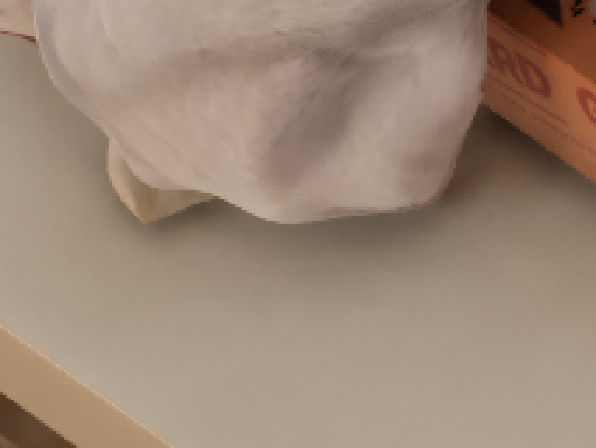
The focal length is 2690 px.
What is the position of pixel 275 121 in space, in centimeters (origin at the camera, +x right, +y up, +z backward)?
(-0.5, 2.3, -60.9)

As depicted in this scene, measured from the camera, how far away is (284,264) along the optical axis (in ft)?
2.15

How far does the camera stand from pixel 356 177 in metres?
0.62

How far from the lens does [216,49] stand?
60.1 cm

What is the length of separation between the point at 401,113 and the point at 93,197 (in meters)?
0.10

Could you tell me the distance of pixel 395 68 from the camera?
60.6 cm

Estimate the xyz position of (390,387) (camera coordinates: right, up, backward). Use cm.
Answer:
(2.2, -3.8, -63.2)

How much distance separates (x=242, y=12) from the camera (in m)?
0.59

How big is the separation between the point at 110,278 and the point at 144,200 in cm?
2.1

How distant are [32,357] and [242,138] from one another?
3.41 inches

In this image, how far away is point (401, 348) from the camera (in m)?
0.64

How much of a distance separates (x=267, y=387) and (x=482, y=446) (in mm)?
54

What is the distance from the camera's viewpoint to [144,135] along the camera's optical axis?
2.079 ft

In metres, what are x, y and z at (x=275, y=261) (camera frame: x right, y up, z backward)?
(-0.005, -0.009, -0.655)

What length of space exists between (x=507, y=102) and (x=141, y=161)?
0.294ft

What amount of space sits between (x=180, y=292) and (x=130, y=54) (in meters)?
0.07

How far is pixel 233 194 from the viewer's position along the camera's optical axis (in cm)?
62.9

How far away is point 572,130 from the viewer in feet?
2.08
